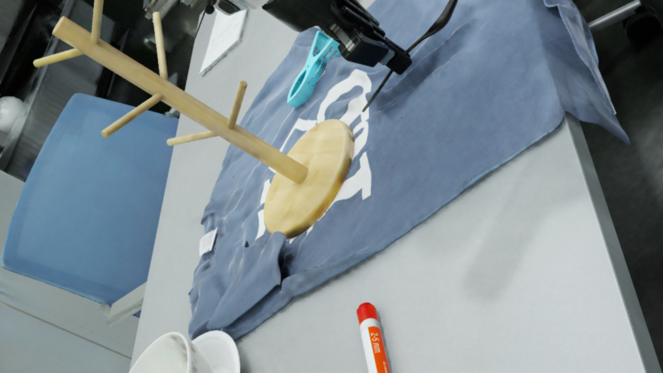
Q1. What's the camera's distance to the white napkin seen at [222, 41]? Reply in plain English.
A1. 66.2 in or so.

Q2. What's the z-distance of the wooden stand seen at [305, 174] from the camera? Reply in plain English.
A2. Close to 42.2 in.

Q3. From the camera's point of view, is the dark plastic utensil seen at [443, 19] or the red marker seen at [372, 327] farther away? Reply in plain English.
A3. I'd go with the dark plastic utensil.

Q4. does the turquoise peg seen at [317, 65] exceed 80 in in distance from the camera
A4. No.

